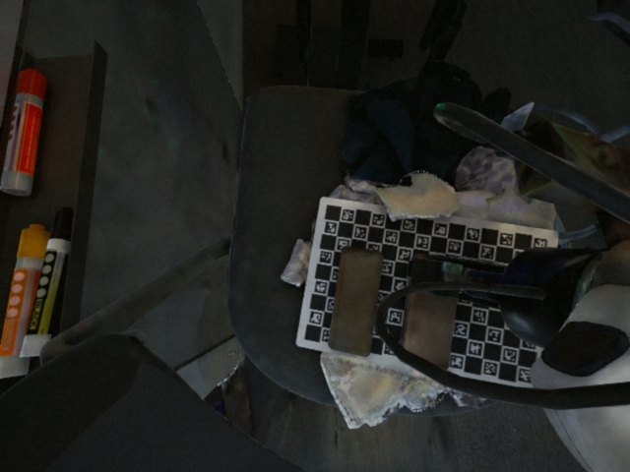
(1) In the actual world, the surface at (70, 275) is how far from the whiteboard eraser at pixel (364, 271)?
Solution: approximately 28.4 cm
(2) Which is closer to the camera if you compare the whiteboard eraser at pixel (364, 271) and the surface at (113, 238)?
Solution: the whiteboard eraser at pixel (364, 271)
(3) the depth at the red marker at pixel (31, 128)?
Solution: approximately 25.8 cm
